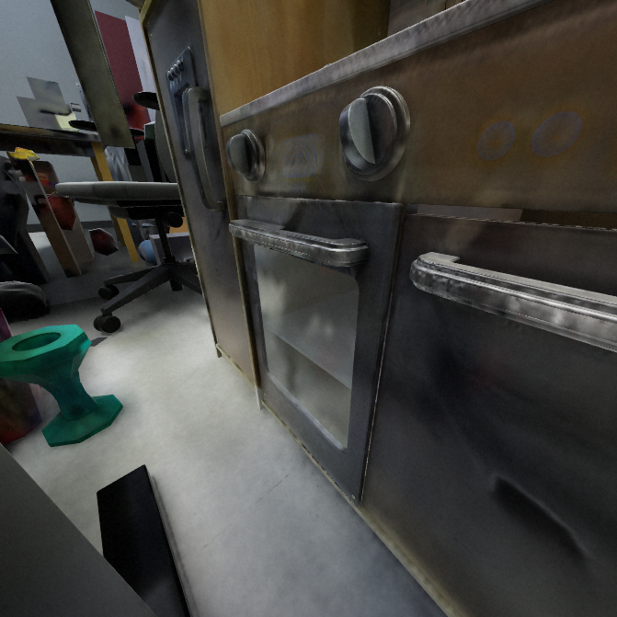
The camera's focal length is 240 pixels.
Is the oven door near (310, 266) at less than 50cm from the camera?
yes
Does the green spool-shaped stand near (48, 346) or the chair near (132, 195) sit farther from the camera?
the chair
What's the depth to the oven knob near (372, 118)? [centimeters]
about 17.0cm
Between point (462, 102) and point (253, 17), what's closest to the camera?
point (462, 102)
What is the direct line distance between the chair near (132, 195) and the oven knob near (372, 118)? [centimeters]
about 86.8cm
